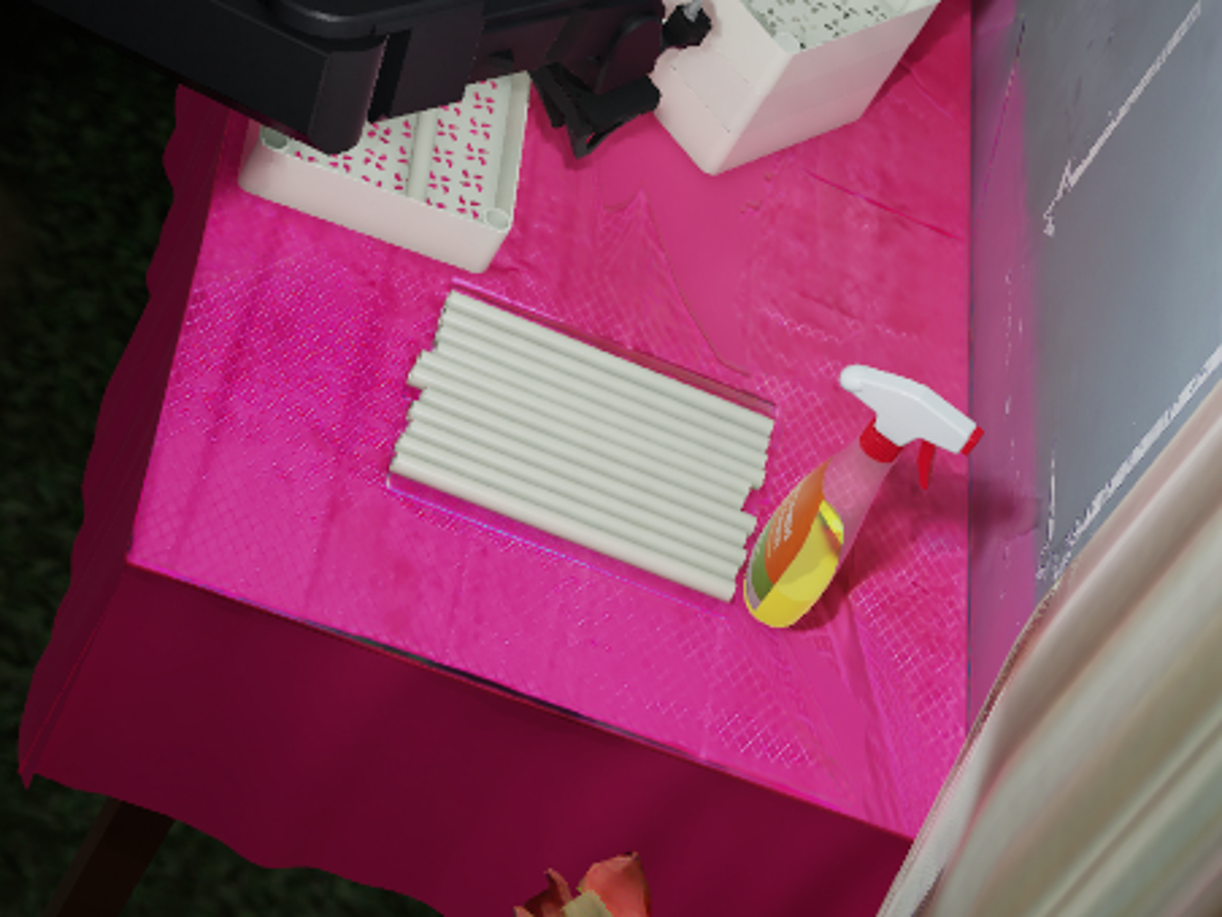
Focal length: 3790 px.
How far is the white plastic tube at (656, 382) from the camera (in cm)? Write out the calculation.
True size ≈ 28.5 cm
Edges: (446, 298), (772, 428)
Size in pixels = √((772 - 446)² + (428 - 298)²) = 351 px
Depth = focal length · true size / size in pixels = 3790 · 28.5 / 351 = 307.7 cm
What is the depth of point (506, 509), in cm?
288.3
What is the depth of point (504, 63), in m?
2.769
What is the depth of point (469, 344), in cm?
297.1
